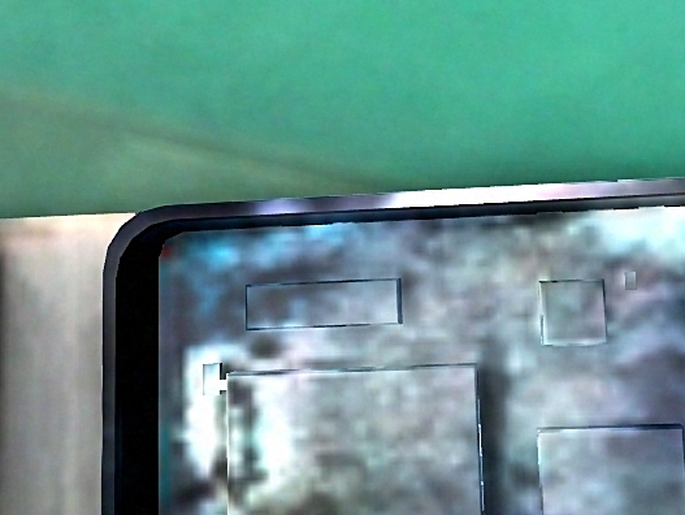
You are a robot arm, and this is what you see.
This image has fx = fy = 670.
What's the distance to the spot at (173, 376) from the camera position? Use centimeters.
8.0 cm.
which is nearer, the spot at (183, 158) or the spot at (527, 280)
The spot at (527, 280).
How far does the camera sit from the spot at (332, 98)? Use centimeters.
9.3 cm.
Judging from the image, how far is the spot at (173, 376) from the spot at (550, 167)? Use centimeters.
5.3 cm.
